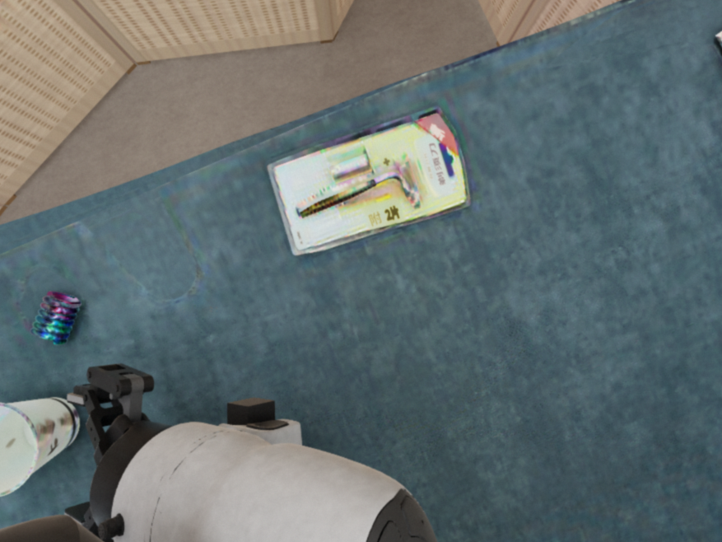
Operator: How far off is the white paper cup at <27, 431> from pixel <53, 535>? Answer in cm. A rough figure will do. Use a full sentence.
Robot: The real-world distance between pixel <53, 535> and the white paper cup at <27, 431> is approximately 41 cm.
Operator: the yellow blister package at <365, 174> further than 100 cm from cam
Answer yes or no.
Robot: no
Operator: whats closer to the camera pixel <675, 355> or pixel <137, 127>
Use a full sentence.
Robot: Of the two, pixel <675, 355> and pixel <137, 127>, the one nearest the camera is pixel <675, 355>.
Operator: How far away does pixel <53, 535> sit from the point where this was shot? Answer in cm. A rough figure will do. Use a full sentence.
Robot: The estimated depth of pixel <53, 535> from the camera is 17 cm.
